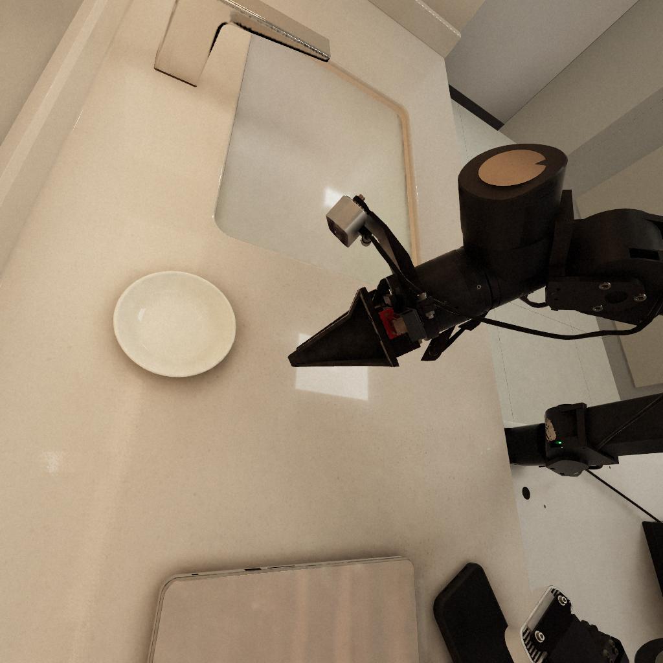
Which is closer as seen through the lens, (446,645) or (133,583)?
(133,583)

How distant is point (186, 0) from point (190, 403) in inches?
16.02

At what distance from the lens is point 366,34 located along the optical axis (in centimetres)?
71.2

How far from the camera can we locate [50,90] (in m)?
0.297

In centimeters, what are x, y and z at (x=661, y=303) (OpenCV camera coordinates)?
(21.7, -1.8, 23.3)

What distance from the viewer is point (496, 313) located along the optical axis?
201.7 cm

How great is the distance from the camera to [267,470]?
0.330 metres

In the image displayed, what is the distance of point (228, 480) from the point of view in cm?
31.0

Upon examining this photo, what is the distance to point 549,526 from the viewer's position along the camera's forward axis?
562 millimetres

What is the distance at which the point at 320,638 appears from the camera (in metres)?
0.282

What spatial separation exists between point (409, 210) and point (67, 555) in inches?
23.82

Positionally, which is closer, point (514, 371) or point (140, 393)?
point (140, 393)

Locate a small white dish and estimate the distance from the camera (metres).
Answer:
(153, 321), 0.318 metres

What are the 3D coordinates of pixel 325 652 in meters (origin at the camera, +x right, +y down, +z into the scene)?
(-0.005, 0.255, 0.281)

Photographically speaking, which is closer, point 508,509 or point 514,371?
point 508,509

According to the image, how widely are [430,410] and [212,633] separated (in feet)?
1.030

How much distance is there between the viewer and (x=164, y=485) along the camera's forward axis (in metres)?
0.286

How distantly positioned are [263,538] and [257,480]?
0.157ft
